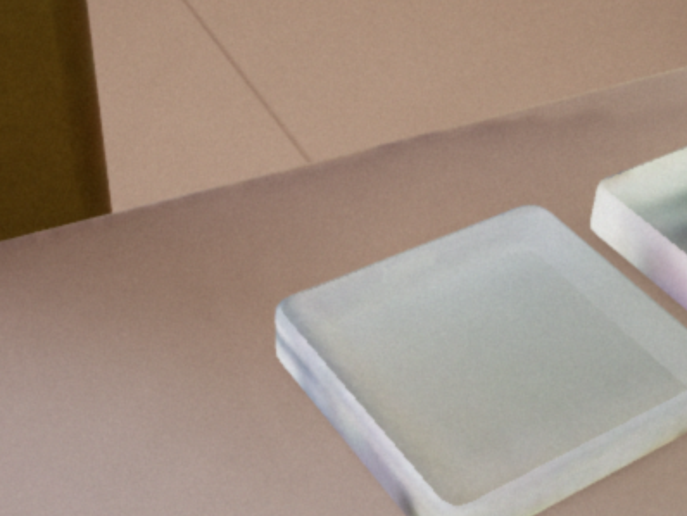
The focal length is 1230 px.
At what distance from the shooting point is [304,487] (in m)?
0.248

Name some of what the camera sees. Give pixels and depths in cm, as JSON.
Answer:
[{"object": "translucent flat box", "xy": [477, 423], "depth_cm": 24.2}]

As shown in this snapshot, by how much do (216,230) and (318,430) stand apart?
71 millimetres

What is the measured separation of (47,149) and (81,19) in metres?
0.050

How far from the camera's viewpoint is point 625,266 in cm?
30.3

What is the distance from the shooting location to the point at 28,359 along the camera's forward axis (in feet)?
0.900

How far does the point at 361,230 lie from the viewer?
311 millimetres

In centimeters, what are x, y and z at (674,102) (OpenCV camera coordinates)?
(9.8, -4.6, 36.1)

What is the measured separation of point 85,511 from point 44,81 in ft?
0.759

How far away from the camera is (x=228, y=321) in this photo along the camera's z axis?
0.934 feet

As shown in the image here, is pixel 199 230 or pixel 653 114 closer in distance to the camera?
pixel 199 230

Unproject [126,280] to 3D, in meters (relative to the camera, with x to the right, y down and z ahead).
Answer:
(-0.051, 0.005, 0.295)

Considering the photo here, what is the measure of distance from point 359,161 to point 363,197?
16mm

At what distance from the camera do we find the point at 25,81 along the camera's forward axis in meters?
0.435

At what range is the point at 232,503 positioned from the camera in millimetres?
245

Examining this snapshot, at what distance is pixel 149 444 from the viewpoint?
0.841 ft

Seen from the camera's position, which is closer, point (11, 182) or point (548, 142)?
point (548, 142)

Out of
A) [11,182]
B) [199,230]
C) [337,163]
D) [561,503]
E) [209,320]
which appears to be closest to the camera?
[561,503]
